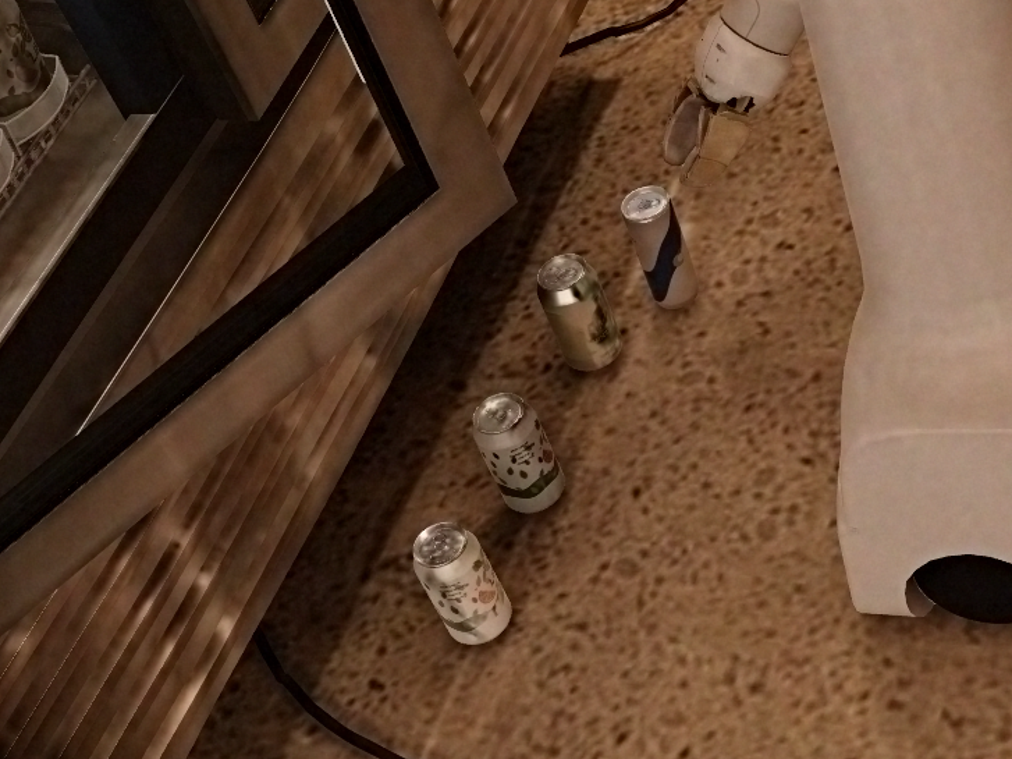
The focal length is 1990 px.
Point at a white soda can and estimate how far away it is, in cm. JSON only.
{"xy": [450, 545], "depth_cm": 185.5}
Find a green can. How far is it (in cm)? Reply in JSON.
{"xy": [561, 301], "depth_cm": 205.1}
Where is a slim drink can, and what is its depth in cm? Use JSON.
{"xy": [666, 276], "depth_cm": 212.0}
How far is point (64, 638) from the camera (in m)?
1.585
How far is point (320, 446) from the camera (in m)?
1.893
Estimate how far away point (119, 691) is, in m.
1.656
